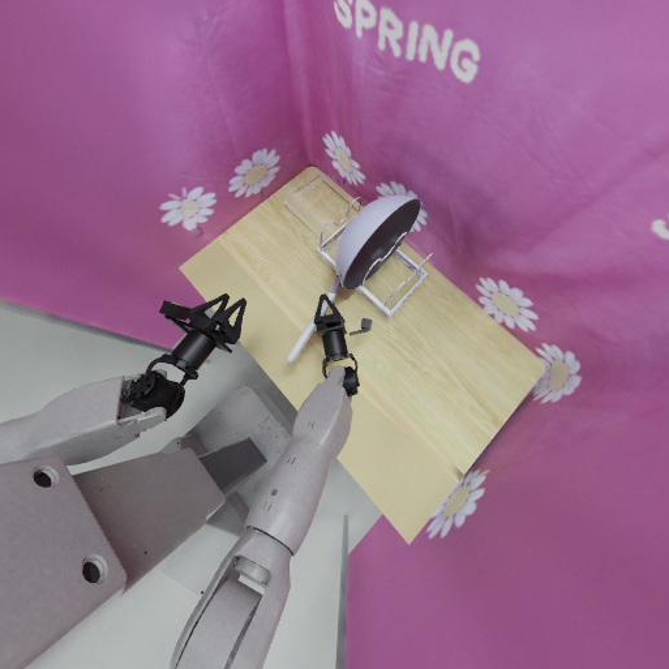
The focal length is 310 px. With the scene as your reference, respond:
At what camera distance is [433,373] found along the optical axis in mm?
934

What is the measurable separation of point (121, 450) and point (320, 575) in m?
1.058

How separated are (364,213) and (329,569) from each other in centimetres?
150.4

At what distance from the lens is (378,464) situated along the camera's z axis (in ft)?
2.963

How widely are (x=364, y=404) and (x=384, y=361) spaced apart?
0.131 m

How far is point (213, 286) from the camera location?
3.348 feet

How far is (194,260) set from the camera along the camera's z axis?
3.416 feet

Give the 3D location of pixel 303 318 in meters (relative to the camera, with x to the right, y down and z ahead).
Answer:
(-0.086, -0.065, 0.985)

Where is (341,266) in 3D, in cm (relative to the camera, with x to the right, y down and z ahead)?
(2.4, -18.0, 76.6)

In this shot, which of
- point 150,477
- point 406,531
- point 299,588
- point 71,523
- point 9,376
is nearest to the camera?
point 71,523

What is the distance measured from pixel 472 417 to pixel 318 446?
490mm

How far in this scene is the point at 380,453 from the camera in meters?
0.908

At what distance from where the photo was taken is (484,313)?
3.133 feet

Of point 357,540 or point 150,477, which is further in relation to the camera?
point 357,540

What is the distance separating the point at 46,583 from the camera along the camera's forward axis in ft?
1.201

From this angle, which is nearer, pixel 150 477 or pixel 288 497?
pixel 288 497

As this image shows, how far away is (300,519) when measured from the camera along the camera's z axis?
580 millimetres
